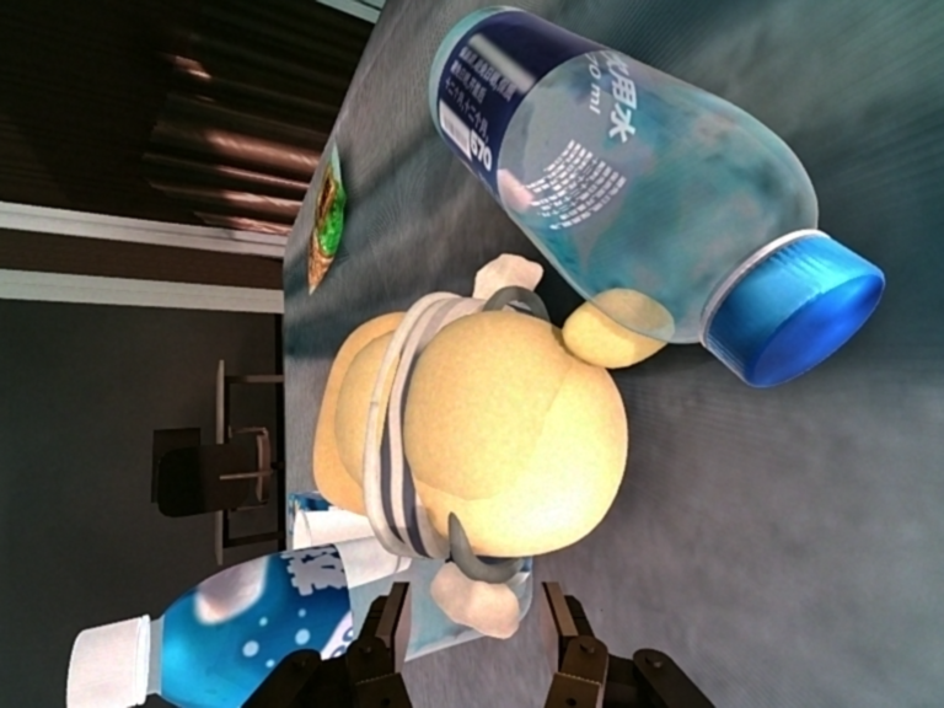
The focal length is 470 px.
am I lined up on the surface at (x=271, y=574) to within 3.7 cm
a: Yes b: No

b

am I lined up on the surface at (x=371, y=465) to within 5 cm
a: No b: Yes

a

How do I reposition the tool tip sideways and up or down so it's aimed at the surface at (x=370, y=325)?
a: 5.2 cm right, then 11.4 cm down b: 5.2 cm left, then 11.4 cm up c: 5.2 cm left, then 11.4 cm down d: 5.2 cm right, then 11.4 cm up

b

